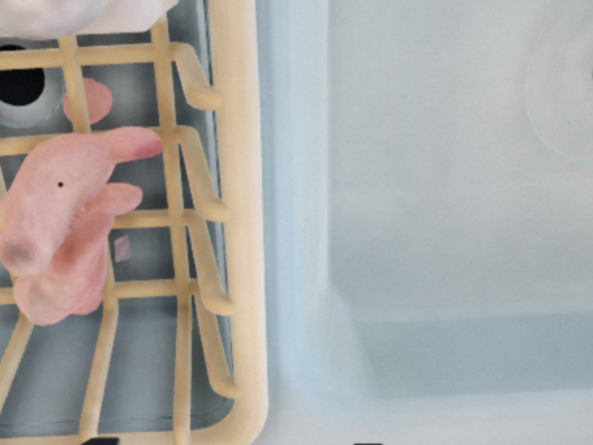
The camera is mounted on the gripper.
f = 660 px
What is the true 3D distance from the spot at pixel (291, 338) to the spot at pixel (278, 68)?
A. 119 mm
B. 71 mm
B
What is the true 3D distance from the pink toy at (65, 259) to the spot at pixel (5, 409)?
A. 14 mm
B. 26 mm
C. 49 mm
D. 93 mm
C
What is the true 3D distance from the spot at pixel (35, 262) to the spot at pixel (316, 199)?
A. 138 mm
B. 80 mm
B
